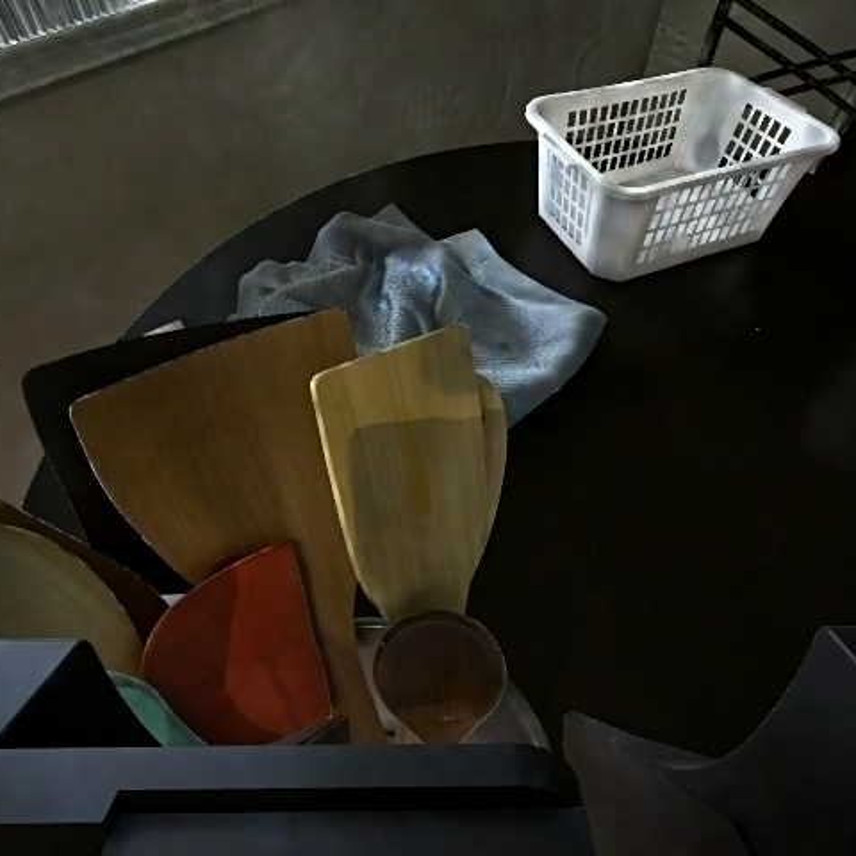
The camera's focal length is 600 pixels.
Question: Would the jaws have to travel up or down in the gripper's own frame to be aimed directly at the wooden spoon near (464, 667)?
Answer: down

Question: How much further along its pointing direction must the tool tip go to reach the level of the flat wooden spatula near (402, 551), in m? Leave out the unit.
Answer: 0.051

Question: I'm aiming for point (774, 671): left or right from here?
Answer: right

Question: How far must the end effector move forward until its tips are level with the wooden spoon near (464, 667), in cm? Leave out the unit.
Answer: 5.1

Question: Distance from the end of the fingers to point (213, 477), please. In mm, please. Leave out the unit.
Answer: 102

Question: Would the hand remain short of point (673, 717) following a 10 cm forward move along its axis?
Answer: yep

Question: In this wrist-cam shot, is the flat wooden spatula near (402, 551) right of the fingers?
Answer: nope

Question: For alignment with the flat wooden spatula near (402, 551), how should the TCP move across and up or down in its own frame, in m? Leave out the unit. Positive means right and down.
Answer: (-0.017, -0.016)

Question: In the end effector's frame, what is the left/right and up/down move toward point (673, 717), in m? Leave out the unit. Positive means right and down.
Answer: (0.139, 0.188)

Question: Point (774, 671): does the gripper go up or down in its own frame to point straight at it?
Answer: down

